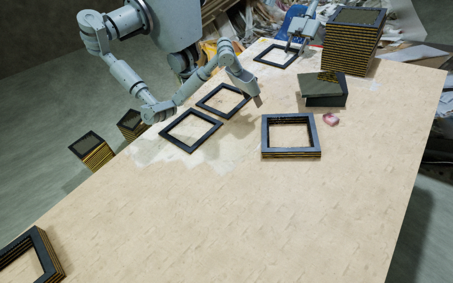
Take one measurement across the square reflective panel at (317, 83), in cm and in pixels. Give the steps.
Actual size ≈ 15.9 cm
Edges: (299, 84), (338, 82)
Size in the image = sqrt((338 - 299)^2 + (84 - 82)^2) = 39 px
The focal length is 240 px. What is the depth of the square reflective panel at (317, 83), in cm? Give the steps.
Distance from the camera = focal length * actual size / size in the image = 240 * 15.9 / 39 = 97.8 cm
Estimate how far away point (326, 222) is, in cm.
71.3
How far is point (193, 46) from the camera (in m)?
1.292
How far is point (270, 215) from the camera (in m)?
0.752
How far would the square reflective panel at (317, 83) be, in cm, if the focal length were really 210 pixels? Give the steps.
Distance from the camera = focal length * actual size / size in the image = 210 * 15.9 / 39 = 85.6 cm
